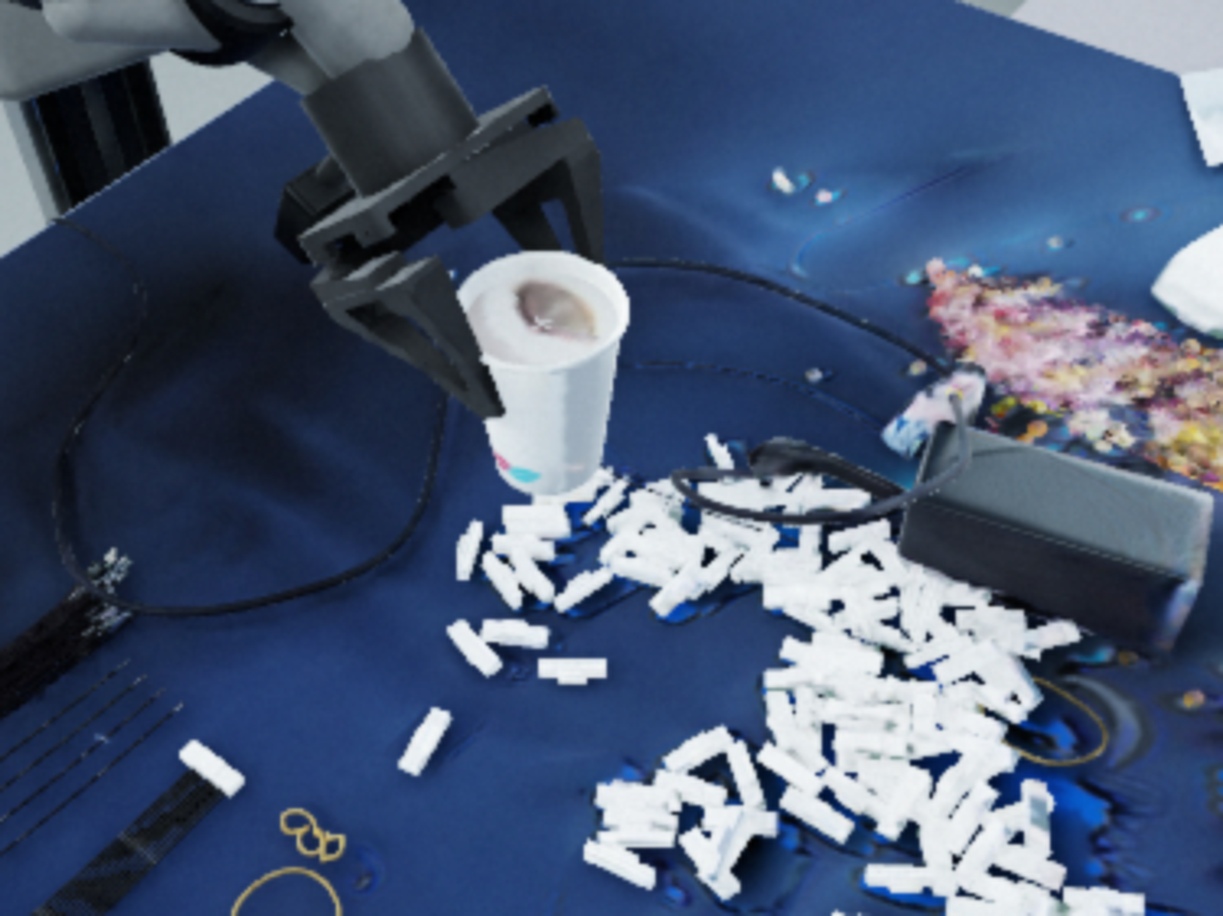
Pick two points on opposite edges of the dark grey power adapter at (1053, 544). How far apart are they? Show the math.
Actual size ≈ 7.4 cm
Edge pixels: (1034, 615), (1079, 456)
Size in pixels = √((1079 - 1034)² + (615 - 456)²) = 165 px
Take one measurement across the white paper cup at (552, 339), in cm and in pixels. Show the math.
Actual size ≈ 10.2 cm
Edge pixels: (533, 251), (583, 481)
Size in pixels = √((583 - 533)² + (481 - 251)²) = 235 px
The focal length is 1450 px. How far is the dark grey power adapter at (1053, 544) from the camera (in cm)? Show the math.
Depth = focal length · actual size / size in pixels = 1450 · 7.4 / 165 = 65.0 cm
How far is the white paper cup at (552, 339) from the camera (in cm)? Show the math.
Depth = focal length · actual size / size in pixels = 1450 · 10.2 / 235 = 62.9 cm
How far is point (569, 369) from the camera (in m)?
0.564
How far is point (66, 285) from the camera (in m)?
0.820
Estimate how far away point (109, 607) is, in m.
0.661
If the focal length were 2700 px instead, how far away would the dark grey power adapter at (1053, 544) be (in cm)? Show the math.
Depth = focal length · actual size / size in pixels = 2700 · 7.4 / 165 = 121.1 cm
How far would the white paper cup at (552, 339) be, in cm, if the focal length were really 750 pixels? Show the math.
Depth = focal length · actual size / size in pixels = 750 · 10.2 / 235 = 32.6 cm
